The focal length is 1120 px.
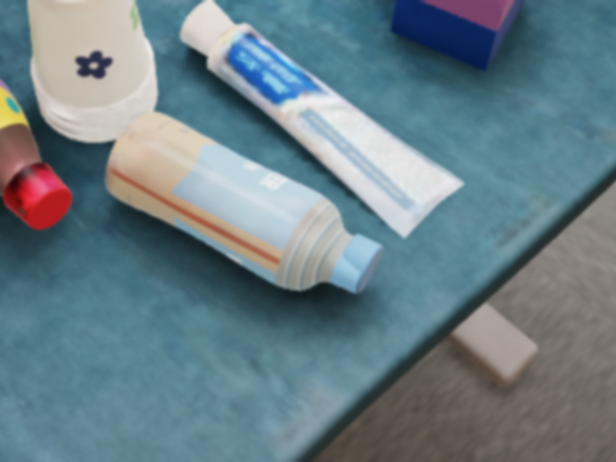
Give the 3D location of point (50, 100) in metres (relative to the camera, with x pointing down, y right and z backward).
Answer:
(-0.078, -0.154, -0.668)

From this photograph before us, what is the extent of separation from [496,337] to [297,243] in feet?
2.905

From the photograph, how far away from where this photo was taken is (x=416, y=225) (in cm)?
67.0

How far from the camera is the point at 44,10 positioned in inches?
24.02

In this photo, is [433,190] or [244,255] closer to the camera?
[244,255]

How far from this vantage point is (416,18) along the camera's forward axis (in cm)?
72.8

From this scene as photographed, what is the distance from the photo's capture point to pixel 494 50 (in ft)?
2.409

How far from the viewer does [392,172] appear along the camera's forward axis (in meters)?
0.682

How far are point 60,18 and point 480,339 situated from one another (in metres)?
0.937

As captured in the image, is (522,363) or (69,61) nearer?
(69,61)

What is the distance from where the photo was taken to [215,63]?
0.705 metres

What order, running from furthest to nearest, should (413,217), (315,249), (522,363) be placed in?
(522,363) → (413,217) → (315,249)

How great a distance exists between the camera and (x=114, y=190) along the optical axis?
0.641 m

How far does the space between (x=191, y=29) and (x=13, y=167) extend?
157mm

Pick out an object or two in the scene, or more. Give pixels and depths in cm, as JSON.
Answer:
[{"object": "blue-capped bottle", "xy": [228, 185], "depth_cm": 61.4}]

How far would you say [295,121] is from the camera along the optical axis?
2.253ft

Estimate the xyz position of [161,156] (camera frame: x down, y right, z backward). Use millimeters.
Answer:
(-41, -82, -621)

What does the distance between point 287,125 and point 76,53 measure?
0.137m
